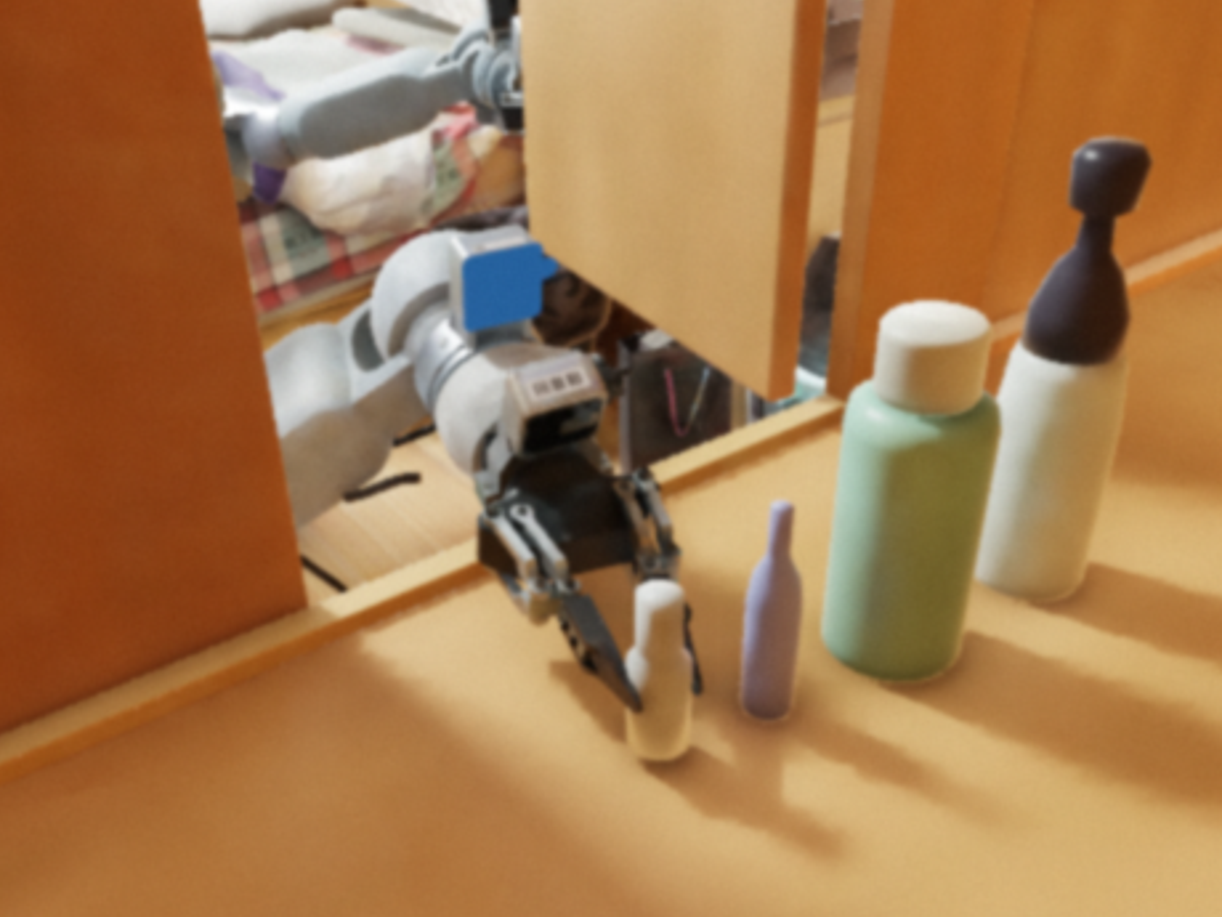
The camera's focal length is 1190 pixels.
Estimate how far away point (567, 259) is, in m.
1.007
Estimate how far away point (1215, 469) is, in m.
0.681
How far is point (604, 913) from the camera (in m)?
0.458
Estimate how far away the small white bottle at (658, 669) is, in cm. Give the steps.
Physical size ≈ 2.7 cm
Endpoints: (626, 669), (693, 669)
Apparent size = 693 − 626 = 67 px
Distance = focal length × physical size ÷ apparent size = 1190 × 2.7 ÷ 67 = 48.0 cm
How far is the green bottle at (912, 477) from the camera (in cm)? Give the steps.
Physical size ≈ 17.3 cm
Endpoints: (874, 680), (946, 303)
Apparent size = √((946 − 874)² + (680 − 303)²) = 384 px
Distance = focal length × physical size ÷ apparent size = 1190 × 17.3 ÷ 384 = 53.6 cm
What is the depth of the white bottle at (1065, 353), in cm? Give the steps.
Physical size ≈ 21.9 cm
Endpoints: (1035, 600), (1093, 138)
Apparent size = √((1093 − 1035)² + (600 − 138)²) = 466 px
Distance = focal length × physical size ÷ apparent size = 1190 × 21.9 ÷ 466 = 55.9 cm
